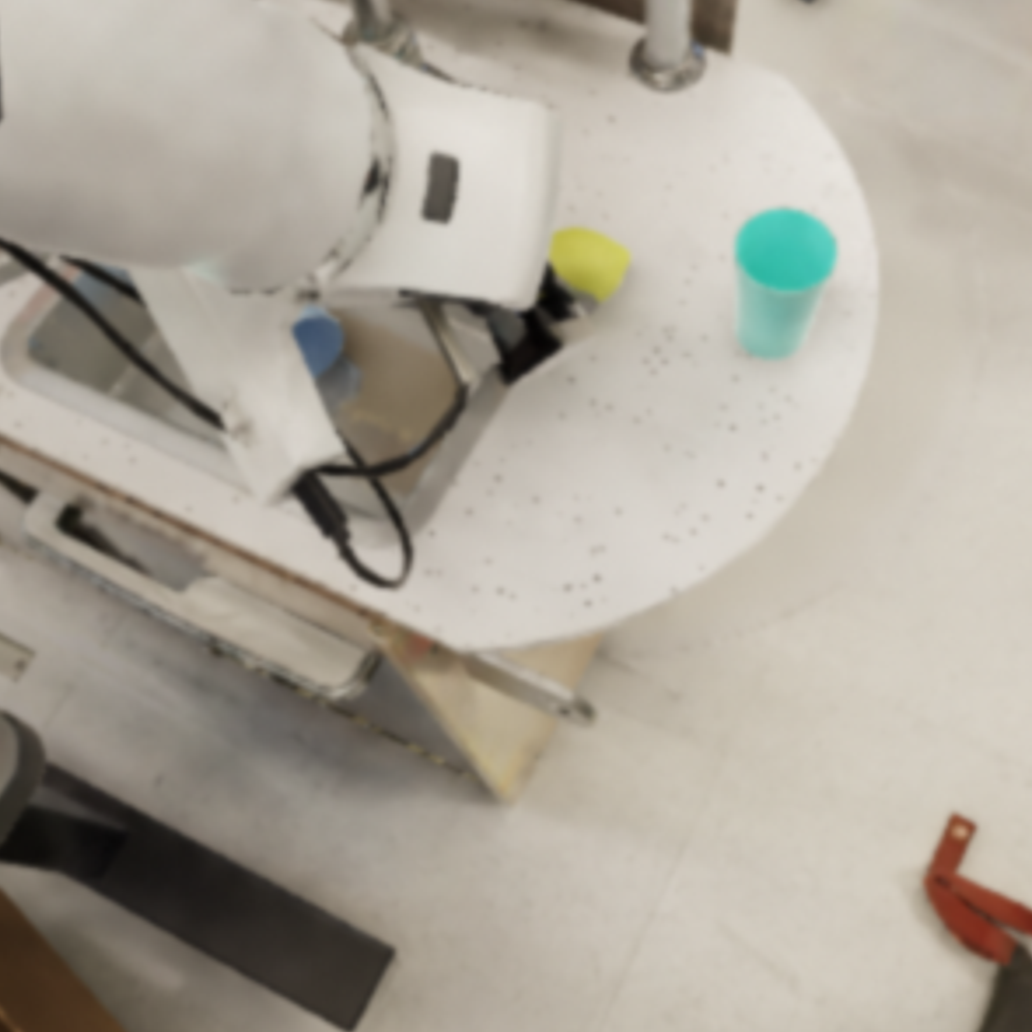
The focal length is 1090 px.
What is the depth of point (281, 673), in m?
0.641
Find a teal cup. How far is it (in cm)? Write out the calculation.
Position in the image: (781, 302)
Edge pixels: (787, 207), (787, 355)
Size in pixels = 355 - 207 = 148 px
True size ~ 7.3 cm
Distance = focal length * true size / size in pixels = 1090 * 7.3 / 148 = 53.8 cm
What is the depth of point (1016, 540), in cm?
114.0
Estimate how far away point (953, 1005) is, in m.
0.975
